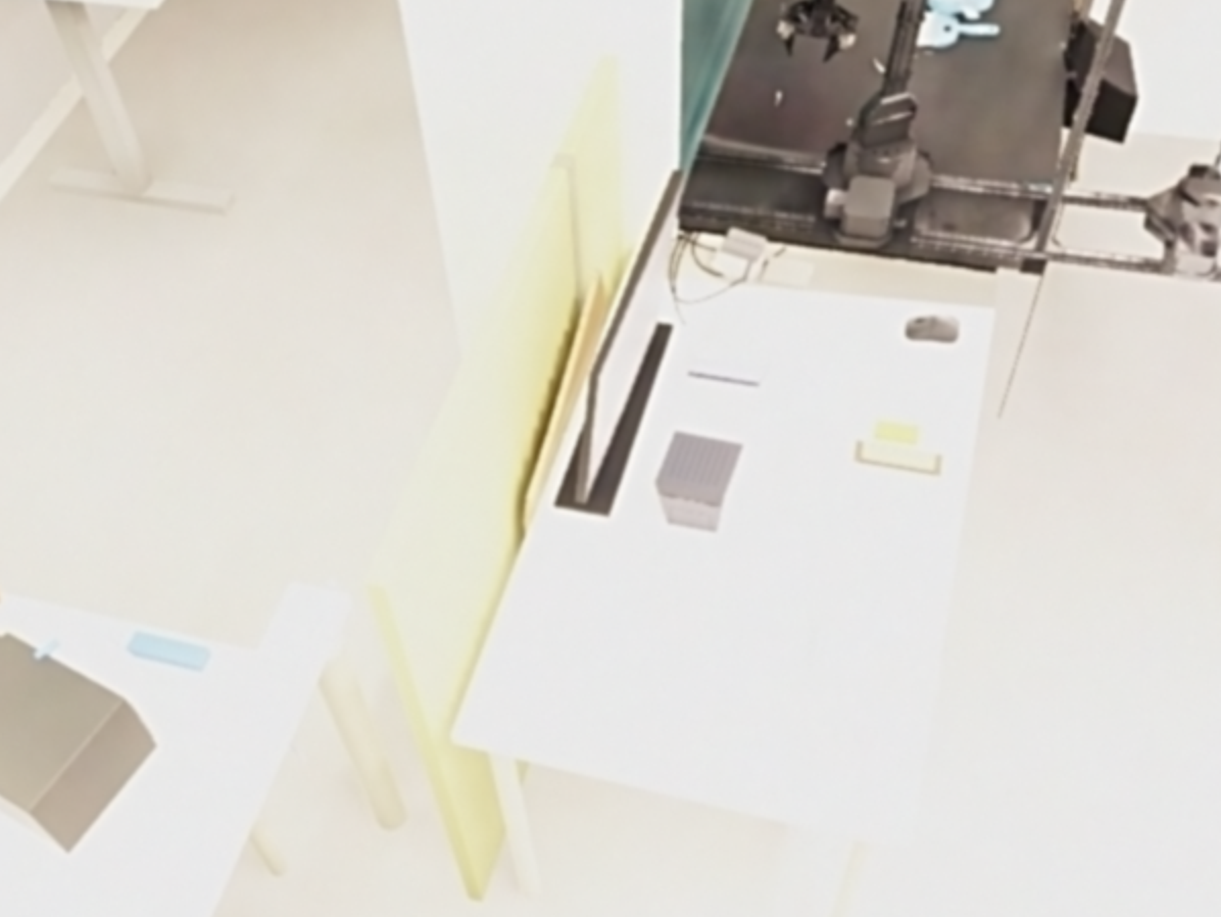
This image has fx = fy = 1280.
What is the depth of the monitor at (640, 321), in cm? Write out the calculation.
Actual size ≈ 52.7 cm
Edges: (577, 512), (677, 214)
Size in pixels = √((677 - 577)² + (512 - 214)²) = 314 px
Distance = focal length · actual size / size in pixels = 1280 · 52.7 / 314 = 214.8 cm
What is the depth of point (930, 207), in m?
2.46
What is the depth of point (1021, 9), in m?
2.78
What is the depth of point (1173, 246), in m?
2.30
